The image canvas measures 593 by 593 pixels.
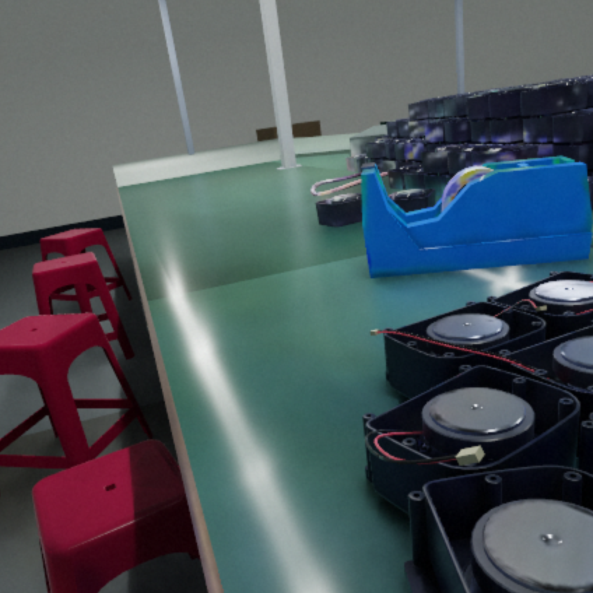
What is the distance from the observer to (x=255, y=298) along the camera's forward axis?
57.4cm

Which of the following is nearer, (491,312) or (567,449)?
(567,449)

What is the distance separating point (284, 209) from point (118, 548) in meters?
0.65

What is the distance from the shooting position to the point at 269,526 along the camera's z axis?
0.797 feet

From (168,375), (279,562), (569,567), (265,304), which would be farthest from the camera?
(265,304)

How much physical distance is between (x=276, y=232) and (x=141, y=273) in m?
0.23

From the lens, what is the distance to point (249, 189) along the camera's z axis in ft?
4.92

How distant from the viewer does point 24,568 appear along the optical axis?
1331 millimetres

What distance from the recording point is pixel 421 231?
0.57 m

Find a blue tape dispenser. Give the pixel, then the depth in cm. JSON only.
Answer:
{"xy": [511, 232], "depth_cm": 55.5}

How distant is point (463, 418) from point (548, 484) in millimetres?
42

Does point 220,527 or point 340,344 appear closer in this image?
point 220,527

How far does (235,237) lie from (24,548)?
3.473ft

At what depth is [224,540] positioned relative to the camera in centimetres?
23.8

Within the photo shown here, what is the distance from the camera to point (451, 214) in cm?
55.8

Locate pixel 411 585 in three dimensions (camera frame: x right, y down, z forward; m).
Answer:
(0.040, 0.100, 0.193)

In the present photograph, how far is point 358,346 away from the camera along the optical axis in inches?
16.64

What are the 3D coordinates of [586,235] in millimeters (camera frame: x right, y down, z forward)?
(264, -54, 541)
